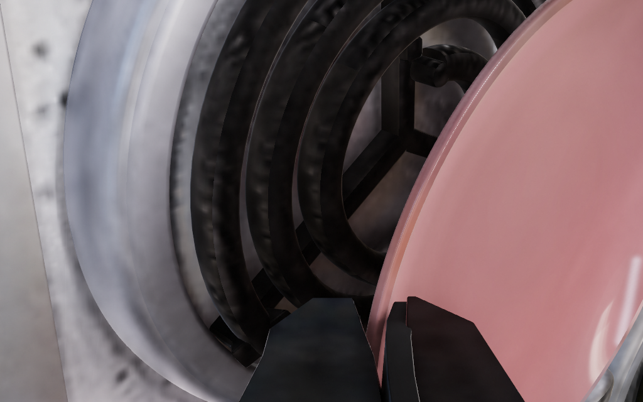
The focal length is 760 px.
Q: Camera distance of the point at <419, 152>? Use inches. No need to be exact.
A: 6
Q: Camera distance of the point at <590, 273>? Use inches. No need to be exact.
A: 6
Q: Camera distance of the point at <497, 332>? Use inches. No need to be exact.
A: 6
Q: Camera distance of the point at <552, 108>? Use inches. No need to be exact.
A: 5
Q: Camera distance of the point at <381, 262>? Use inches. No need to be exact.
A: 6
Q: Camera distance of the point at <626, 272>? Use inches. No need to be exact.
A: 7
